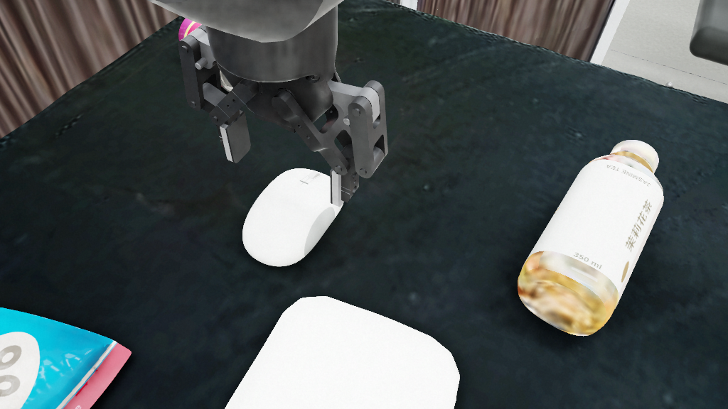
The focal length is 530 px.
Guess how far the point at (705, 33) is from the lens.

107.5 centimetres

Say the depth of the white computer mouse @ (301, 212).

41.2 centimetres

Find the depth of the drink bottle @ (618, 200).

38.5 centimetres

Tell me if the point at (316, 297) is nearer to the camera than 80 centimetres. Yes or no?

yes

